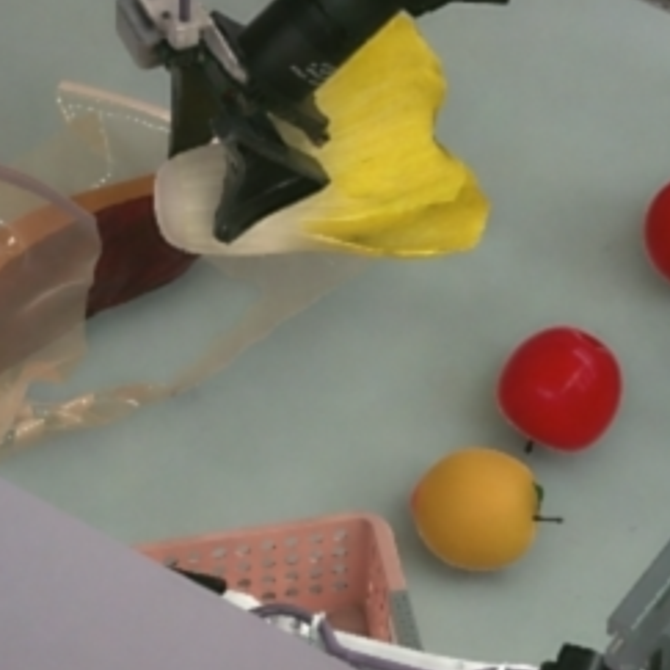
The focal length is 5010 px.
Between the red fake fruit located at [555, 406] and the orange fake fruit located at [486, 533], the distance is 0.11m.
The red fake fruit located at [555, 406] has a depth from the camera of 3.13m.
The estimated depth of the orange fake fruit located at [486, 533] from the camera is 3.07m.
